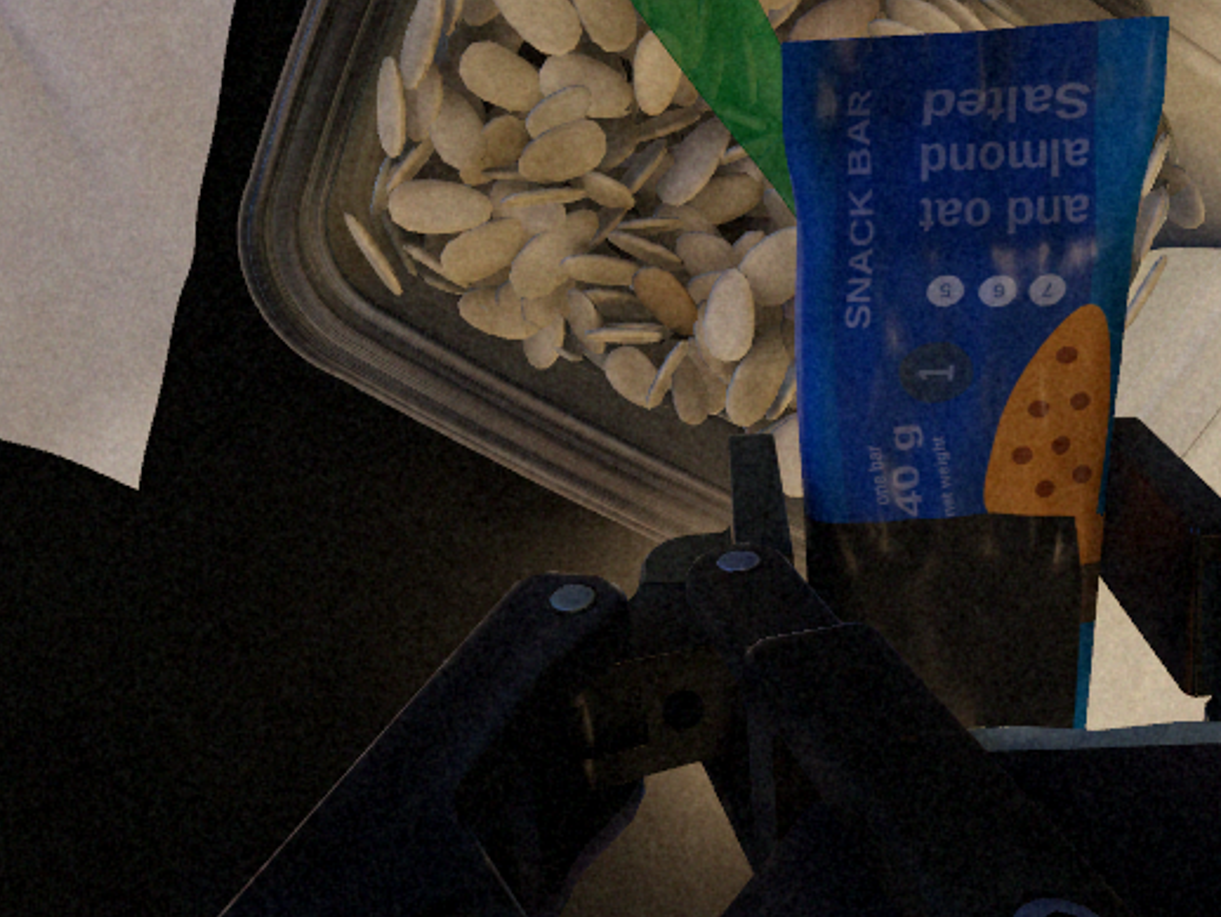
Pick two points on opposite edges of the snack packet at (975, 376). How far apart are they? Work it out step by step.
Real size ≈ 4.2 cm
Endpoints: (797, 381), (1119, 372)
Size in pixels = √((1119 − 797)² + (381 − 372)²) = 322 px
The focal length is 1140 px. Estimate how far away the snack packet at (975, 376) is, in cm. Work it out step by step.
Distance from the camera = focal length × real size ÷ size in pixels = 1140 × 4.2 ÷ 322 = 14.9 cm
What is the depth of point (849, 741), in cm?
8.7
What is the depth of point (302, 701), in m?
0.337
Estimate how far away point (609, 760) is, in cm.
12.2
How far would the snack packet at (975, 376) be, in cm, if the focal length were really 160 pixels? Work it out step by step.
Distance from the camera = focal length × real size ÷ size in pixels = 160 × 4.2 ÷ 322 = 2.1 cm
